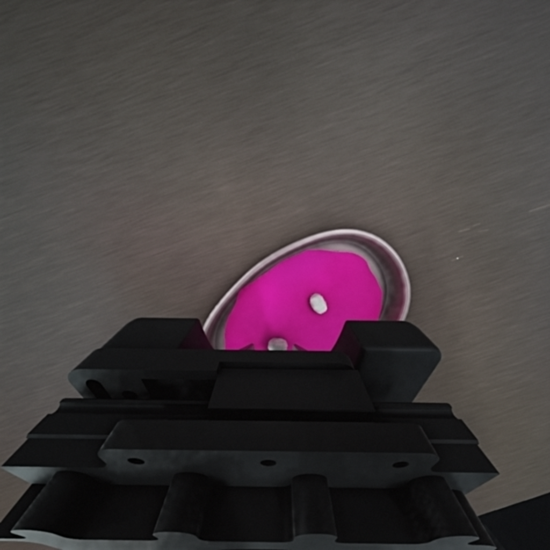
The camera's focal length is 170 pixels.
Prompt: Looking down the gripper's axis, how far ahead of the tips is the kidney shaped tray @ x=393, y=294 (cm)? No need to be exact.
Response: 3 centimeters

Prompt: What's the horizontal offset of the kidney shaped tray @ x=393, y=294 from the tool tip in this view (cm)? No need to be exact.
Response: Right by 11 centimeters

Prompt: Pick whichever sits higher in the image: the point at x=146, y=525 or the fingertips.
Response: The fingertips

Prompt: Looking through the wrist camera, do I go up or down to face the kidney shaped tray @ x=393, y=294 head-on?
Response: Up

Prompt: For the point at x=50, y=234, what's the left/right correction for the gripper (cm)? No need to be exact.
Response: Left by 20 centimeters

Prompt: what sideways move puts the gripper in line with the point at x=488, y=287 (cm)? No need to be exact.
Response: Right by 21 centimeters

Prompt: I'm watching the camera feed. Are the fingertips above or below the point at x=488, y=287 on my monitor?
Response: Below

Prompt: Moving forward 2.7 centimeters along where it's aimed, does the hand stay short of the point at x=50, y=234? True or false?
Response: True

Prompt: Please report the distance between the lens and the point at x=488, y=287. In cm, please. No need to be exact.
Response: 17 centimeters

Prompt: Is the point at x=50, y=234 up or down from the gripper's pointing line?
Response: Up

